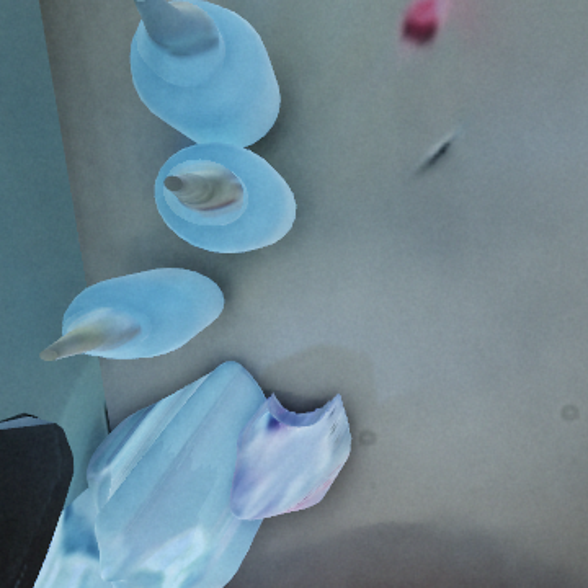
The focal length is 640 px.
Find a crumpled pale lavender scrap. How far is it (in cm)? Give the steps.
Pixel: (267, 456)
Edge pixels: (237, 456), (347, 456)
Apparent size = 347 - 237 = 110 px
True size ≈ 4.3 cm
Depth = focal length * true size / apparent size = 640 * 4.3 / 110 = 25.0 cm
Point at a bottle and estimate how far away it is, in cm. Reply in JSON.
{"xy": [195, 198], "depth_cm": 14.5}
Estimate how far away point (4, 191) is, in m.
0.20
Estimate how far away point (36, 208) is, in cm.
21.9
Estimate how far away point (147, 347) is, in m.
0.18
